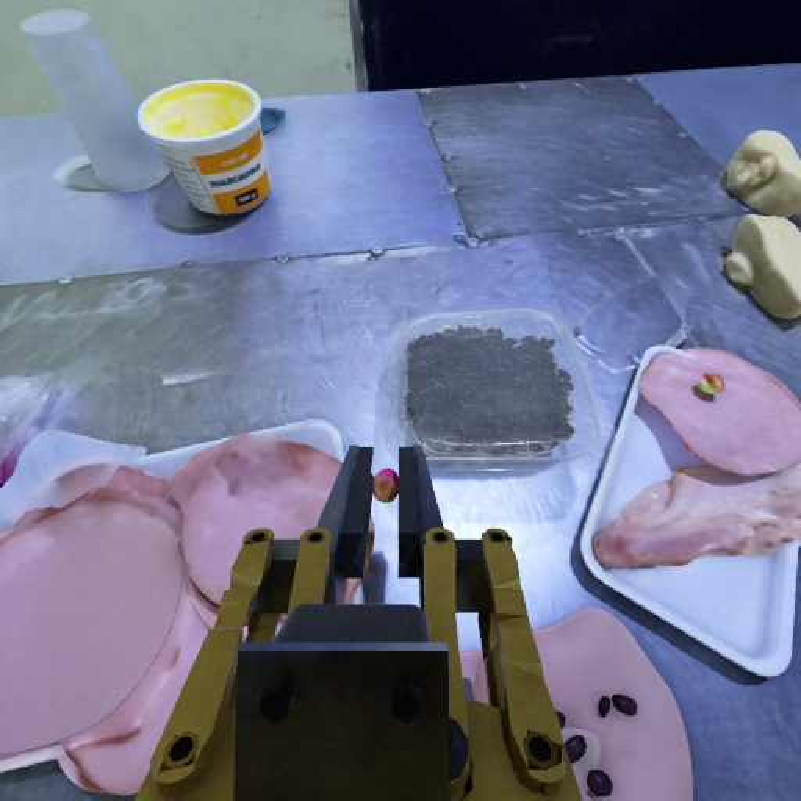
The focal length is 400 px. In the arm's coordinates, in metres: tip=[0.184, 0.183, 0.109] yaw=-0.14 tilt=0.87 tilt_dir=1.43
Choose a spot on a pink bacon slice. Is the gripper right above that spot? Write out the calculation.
Pink bacon slice: at (729, 524)
Spot straight below the gripper: (389, 514)
Error right in the picture: about 0.237 m
Error up in the picture: about -0.008 m
Picture right, in the arm's axes = (cos(yaw), sin(yaw)) = (cos(-0.14), sin(-0.14)) = (0.990, -0.140)
Picture up, in the arm's axes = (-sin(yaw), cos(yaw)) = (0.140, 0.990)
Move = error right * picture right + error up * picture up = 0.237 * (0.990, -0.140) + (-0.008) * (0.140, 0.990) = (0.234, -0.041) m
New position = tip + move = (0.184, 0.183) + (0.234, -0.041) = (0.418, 0.142) m
Distance to move = sqrt(0.234^2 + (-0.041)^2) = 0.238 m
Lined up (within 0.02 m)? 0.238 >= 0.02, so no
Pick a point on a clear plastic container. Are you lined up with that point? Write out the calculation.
Clear plastic container: at (438, 374)
Spot straight below the gripper: (389, 514)
Error right in the picture: about 0.033 m
Error up in the picture: about 0.080 m
Picture right, in the arm's axes = (cos(yaw), sin(yaw)) = (cos(-0.14), sin(-0.14)) = (0.990, -0.140)
Picture up, in the arm's axes = (-sin(yaw), cos(yaw)) = (0.140, 0.990)
Move = error right * picture right + error up * picture up = 0.033 * (0.990, -0.140) + 0.080 * (0.140, 0.990) = (0.044, 0.075) m
New position = tip + move = (0.184, 0.183) + (0.044, 0.075) = (0.228, 0.258) m
Distance to move = sqrt(0.044^2 + 0.075^2) = 0.087 m
Lined up (within 0.02 m)? 0.087 >= 0.02, so no
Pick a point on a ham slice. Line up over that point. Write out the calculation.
Ham slice: at (704, 426)
Spot straight below the gripper: (389, 514)
Error right in the picture: about 0.237 m
Error up in the picture: about 0.062 m
Picture right, in the arm's axes = (cos(yaw), sin(yaw)) = (cos(-0.14), sin(-0.14)) = (0.990, -0.140)
Picture up, in the arm's axes = (-sin(yaw), cos(yaw)) = (0.140, 0.990)
Move = error right * picture right + error up * picture up = 0.237 * (0.990, -0.140) + 0.062 * (0.140, 0.990) = (0.243, 0.028) m
New position = tip + move = (0.184, 0.183) + (0.243, 0.028) = (0.427, 0.211) m
Distance to move = sqrt(0.243^2 + 0.028^2) = 0.245 m
Already lined up (within 0.02 m)? 0.245 >= 0.02, so no
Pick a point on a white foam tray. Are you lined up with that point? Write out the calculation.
White foam tray: at (723, 606)
Spot straight below the gripper: (389, 514)
Error right in the picture: about 0.215 m
Error up in the picture: about -0.059 m
Picture right, in the arm's axes = (cos(yaw), sin(yaw)) = (cos(-0.14), sin(-0.14)) = (0.990, -0.140)
Picture up, in the arm's axes = (-sin(yaw), cos(yaw)) = (0.140, 0.990)
Move = error right * picture right + error up * picture up = 0.215 * (0.990, -0.140) + (-0.059) * (0.140, 0.990) = (0.205, -0.089) m
New position = tip + move = (0.184, 0.183) + (0.205, -0.089) = (0.389, 0.094) m
Distance to move = sqrt(0.205^2 + (-0.089)^2) = 0.223 m
Lined up (within 0.02 m)? 0.223 >= 0.02, so no
